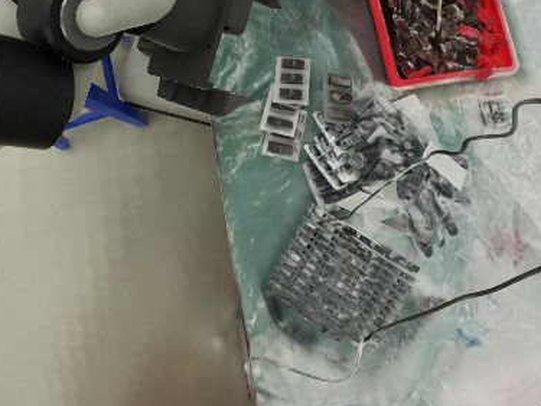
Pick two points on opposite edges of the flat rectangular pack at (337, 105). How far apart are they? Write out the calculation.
True size ~ 8.5 cm
Edges: (337, 73), (338, 124)
Size in pixels = sqrt((338 - 337)**2 + (124 - 73)**2) = 51 px
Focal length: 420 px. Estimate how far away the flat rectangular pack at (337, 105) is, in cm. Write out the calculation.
Distance = focal length * true size / size in pixels = 420 * 8.5 / 51 = 70.0 cm
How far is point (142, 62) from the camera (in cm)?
137.3
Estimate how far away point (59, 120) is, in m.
0.227
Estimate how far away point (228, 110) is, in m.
0.332
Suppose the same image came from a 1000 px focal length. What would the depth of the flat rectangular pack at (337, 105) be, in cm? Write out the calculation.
Distance = focal length * true size / size in pixels = 1000 * 8.5 / 51 = 166.7 cm
